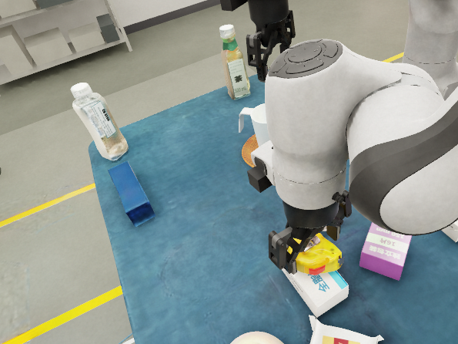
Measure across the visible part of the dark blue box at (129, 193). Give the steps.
Actual size ≈ 4.9 cm
Endpoints: (120, 198), (142, 188)
Size in pixels = √((142 - 120)² + (198 - 188)²) = 24 px
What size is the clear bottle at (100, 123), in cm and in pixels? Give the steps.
Actual size ≈ 17.4 cm
Endpoints: (85, 97), (120, 156)
Size in pixels = √((120 - 85)² + (156 - 97)²) = 69 px
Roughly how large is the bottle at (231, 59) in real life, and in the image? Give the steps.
Actual size ≈ 17.6 cm
Endpoints: (227, 38), (240, 97)
Size in pixels = √((240 - 227)² + (97 - 38)²) = 60 px
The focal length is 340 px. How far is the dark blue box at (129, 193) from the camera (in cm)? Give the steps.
Distance from the camera = focal length · actual size / size in pixels = 340 · 4.9 / 24 = 69.4 cm
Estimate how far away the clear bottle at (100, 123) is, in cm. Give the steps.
Distance from the camera = focal length · actual size / size in pixels = 340 · 17.4 / 69 = 85.7 cm
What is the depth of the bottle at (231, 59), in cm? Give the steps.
Distance from the camera = focal length · actual size / size in pixels = 340 · 17.6 / 60 = 99.7 cm
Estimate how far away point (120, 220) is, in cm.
73.3
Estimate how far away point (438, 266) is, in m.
0.56
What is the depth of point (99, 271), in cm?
151.0
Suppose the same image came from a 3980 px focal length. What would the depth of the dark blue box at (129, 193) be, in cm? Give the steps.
Distance from the camera = focal length · actual size / size in pixels = 3980 · 4.9 / 24 = 812.6 cm
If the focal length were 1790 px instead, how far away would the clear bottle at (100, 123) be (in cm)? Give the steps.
Distance from the camera = focal length · actual size / size in pixels = 1790 · 17.4 / 69 = 451.4 cm
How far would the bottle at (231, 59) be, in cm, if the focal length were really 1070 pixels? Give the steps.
Distance from the camera = focal length · actual size / size in pixels = 1070 · 17.6 / 60 = 313.9 cm
